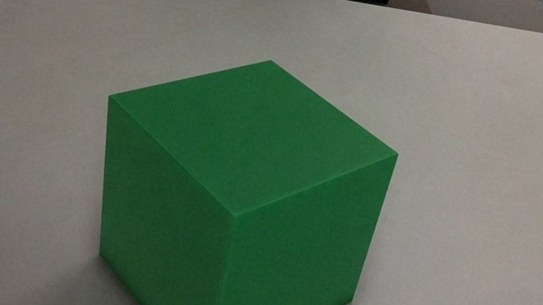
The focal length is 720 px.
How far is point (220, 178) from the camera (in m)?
0.149
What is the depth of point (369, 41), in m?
0.346
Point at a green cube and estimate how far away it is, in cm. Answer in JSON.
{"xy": [289, 178], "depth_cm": 15.4}
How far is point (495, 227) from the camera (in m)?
0.240
